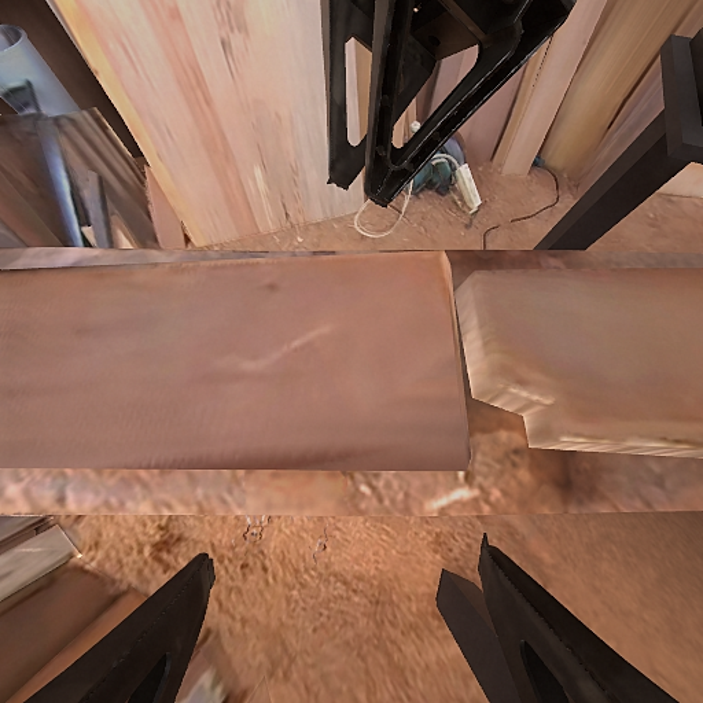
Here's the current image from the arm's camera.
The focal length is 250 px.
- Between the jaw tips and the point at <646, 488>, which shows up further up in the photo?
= The point at <646, 488>.
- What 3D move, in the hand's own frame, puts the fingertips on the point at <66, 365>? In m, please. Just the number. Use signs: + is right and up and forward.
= (-0.162, 0.042, 0.077)
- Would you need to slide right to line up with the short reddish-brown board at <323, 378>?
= No.
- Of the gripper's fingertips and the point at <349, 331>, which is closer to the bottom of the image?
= The gripper's fingertips.
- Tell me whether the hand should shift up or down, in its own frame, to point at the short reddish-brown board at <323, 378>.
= up
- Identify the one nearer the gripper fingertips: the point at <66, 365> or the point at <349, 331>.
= point at <349, 331>
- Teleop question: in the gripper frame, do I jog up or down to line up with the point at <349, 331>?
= up
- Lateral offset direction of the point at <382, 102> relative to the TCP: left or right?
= right
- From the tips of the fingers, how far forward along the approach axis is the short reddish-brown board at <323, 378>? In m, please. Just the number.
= 0.074
